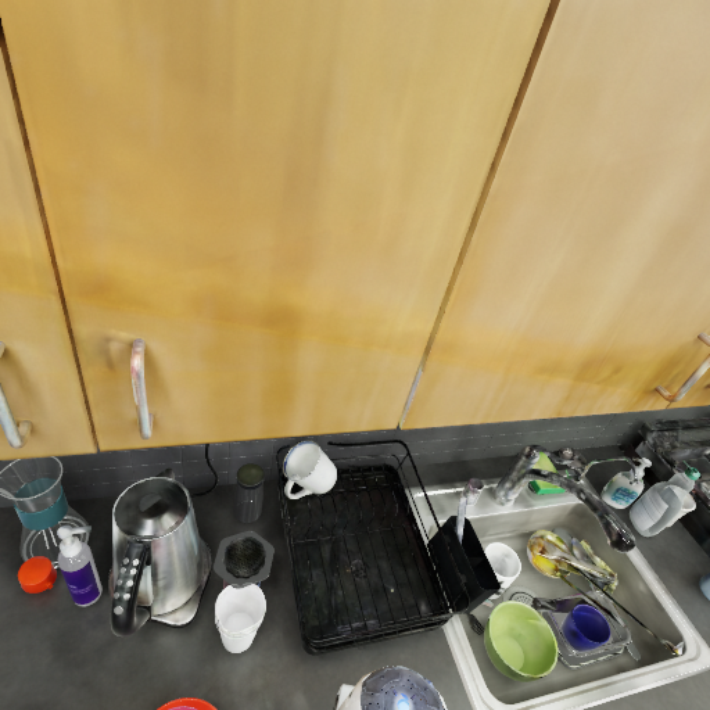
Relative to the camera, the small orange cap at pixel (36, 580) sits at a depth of 82.0 cm.
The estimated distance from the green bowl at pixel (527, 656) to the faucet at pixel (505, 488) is 35.0 cm.
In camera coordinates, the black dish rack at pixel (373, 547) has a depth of 99.5 cm.
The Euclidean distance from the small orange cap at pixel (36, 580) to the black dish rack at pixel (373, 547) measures 61.6 cm.
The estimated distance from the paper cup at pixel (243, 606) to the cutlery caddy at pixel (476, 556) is 44.6 cm.
